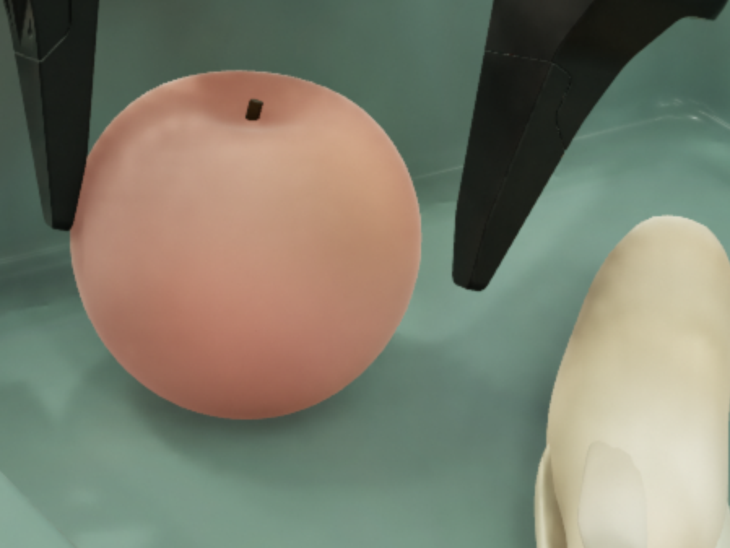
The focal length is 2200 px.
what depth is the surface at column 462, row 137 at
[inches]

Estimated at 22.9 in.

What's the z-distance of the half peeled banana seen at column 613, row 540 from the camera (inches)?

Roughly 15.2 in from the viewpoint.

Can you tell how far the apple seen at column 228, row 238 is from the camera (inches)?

About 16.4 in.

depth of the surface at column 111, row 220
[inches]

That's 16.7 in.

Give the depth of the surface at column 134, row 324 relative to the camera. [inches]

The depth is 16.9 in.

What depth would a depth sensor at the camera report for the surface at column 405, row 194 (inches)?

Depth: 17.3 in.

